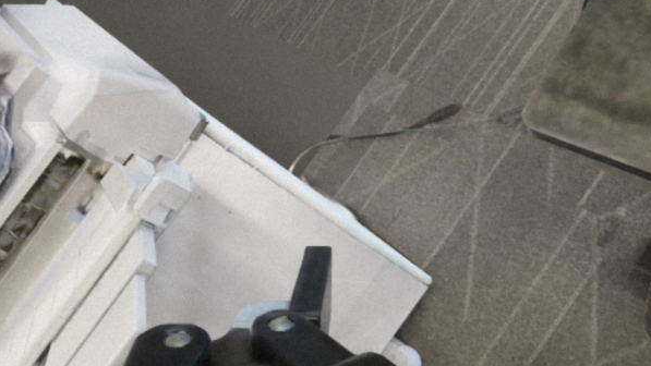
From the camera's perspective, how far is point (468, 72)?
1527 millimetres

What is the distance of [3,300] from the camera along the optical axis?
0.766 m

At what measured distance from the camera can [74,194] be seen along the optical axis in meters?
0.758

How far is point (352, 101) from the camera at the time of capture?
5.615 ft

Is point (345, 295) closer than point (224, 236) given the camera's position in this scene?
No

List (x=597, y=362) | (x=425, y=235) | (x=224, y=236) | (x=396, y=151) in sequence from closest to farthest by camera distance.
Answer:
(x=224, y=236)
(x=597, y=362)
(x=425, y=235)
(x=396, y=151)

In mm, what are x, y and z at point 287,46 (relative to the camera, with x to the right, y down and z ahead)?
(-128, -461, 1984)

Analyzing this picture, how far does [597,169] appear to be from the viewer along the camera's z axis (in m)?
1.235

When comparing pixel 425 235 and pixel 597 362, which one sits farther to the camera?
pixel 425 235

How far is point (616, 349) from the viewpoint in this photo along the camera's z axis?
1.082 metres

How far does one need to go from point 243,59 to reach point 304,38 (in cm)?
26.3

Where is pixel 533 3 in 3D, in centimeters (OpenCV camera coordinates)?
(54.0, -46.5, 150.2)

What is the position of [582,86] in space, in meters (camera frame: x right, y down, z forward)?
(0.232, -0.087, 0.523)

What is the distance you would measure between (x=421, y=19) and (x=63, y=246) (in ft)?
4.066

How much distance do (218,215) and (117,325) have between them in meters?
0.381

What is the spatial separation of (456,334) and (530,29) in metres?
0.783

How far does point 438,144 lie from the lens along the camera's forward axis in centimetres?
148.3

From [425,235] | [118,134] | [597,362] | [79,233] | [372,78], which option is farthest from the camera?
[372,78]

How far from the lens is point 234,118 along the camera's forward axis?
1.979 m

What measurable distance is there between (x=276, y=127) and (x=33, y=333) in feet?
4.056

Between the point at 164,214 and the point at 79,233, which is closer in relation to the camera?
the point at 164,214

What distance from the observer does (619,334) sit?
108.8 centimetres

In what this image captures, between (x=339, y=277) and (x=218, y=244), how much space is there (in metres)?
0.287
